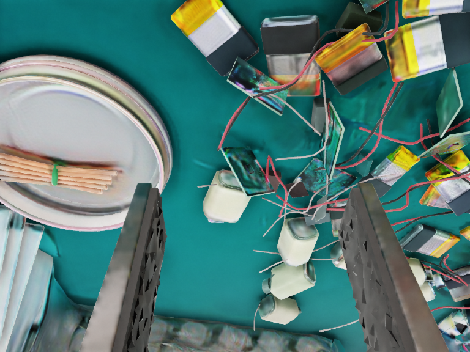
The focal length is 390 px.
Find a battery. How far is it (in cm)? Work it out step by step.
Pixel: (230, 42)
Endpoints: (197, 48), (233, 16)
Apparent size = √((233 - 197)² + (48 - 16)²) = 48 px
Actual size ≈ 1.9 cm
Depth = focal length · actual size / apparent size = 390 · 1.9 / 48 = 15.4 cm
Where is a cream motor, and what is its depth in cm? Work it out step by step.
Pixel: (280, 280)
Endpoints: (262, 289), (314, 268)
Apparent size = √((314 - 262)² + (289 - 268)²) = 56 px
Actual size ≈ 3.5 cm
Depth = focal length · actual size / apparent size = 390 · 3.5 / 56 = 24.4 cm
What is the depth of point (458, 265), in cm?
25.0
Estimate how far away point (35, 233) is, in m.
0.215
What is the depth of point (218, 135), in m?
0.182
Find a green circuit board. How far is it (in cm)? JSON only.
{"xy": [448, 113], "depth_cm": 15.4}
